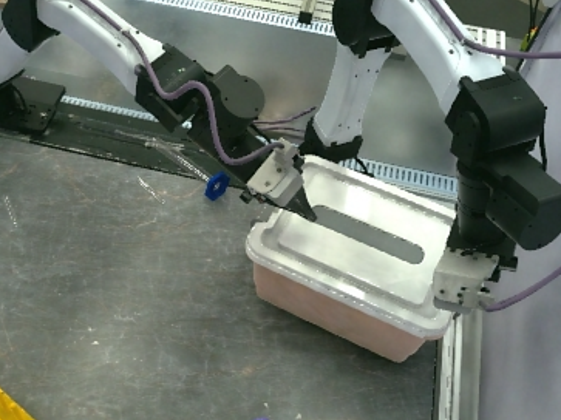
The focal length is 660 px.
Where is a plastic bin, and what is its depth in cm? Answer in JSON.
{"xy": [394, 337], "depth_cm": 90.4}
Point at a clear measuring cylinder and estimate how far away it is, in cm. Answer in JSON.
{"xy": [217, 190], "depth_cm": 114.7}
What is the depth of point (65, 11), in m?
0.838
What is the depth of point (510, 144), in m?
0.668
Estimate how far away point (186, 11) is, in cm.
147.3
